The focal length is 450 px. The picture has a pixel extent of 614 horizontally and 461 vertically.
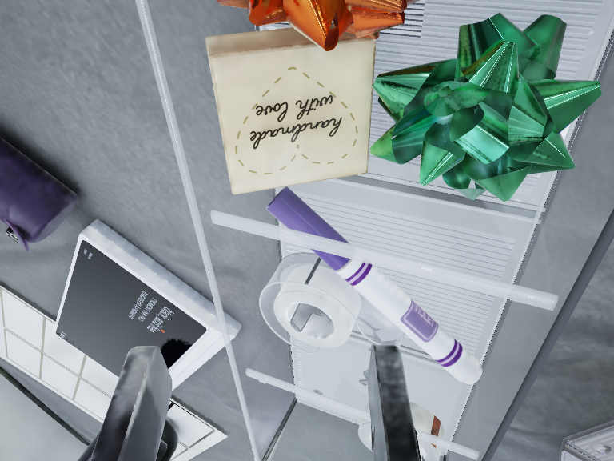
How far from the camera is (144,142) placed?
240 millimetres

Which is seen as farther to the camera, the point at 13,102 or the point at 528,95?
the point at 13,102

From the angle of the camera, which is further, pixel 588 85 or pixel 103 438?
pixel 588 85

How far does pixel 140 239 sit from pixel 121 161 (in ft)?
0.20

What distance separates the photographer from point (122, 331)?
36.0 centimetres

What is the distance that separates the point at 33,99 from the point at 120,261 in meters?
0.11

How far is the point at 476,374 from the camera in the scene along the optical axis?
0.23 m

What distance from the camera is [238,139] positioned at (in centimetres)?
15.0

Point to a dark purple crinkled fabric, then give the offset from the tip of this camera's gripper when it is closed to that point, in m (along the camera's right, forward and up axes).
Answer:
(45, 205), offset (-0.142, 0.142, 0.049)

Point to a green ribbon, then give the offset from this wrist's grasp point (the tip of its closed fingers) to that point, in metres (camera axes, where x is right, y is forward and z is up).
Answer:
(517, 115), offset (0.069, 0.003, 0.066)

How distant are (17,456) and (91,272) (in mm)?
542

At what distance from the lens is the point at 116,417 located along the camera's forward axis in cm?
9.8

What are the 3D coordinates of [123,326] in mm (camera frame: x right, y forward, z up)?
(-143, 352, -74)

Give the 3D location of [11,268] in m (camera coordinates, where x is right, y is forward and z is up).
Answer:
(-0.267, 0.408, -0.034)

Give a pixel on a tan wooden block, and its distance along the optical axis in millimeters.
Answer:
(301,90), 144 millimeters

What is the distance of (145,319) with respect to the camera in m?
0.33

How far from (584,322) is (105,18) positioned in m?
0.25

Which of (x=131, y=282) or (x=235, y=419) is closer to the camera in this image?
(x=131, y=282)

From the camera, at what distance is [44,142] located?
0.27 metres

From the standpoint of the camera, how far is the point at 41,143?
273mm
